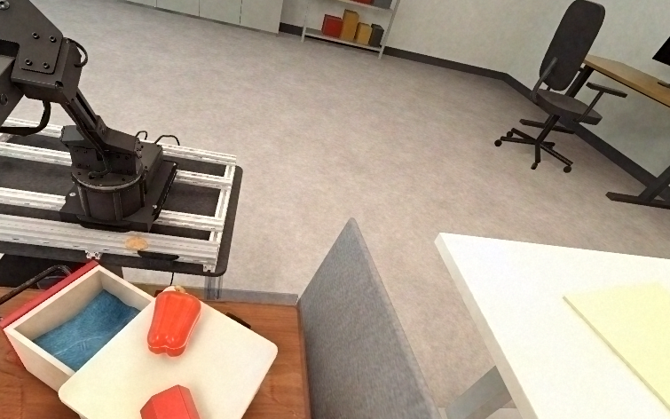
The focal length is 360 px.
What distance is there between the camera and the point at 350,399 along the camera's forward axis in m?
0.430

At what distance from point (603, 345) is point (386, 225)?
135.4 cm

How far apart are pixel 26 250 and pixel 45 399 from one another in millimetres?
275

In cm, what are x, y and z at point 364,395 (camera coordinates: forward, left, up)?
(41.1, -3.2, -21.8)

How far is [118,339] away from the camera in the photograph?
1.095ft

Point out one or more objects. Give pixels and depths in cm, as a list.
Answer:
- drawer (72,293): 38.2 cm

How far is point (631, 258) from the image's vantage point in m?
0.854

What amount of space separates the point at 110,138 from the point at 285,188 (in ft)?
4.834

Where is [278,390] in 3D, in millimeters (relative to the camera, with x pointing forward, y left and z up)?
(443, 75, -233)

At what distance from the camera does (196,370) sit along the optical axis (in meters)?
0.334

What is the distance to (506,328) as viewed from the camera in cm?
57.4

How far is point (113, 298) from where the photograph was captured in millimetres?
423

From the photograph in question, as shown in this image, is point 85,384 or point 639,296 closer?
point 85,384

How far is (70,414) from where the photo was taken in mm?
354

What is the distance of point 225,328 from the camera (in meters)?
0.379

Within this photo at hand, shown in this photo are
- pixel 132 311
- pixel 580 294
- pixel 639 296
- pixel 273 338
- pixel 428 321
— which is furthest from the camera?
pixel 428 321

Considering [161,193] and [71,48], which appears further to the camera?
[161,193]

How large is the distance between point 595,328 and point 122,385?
70.3 cm
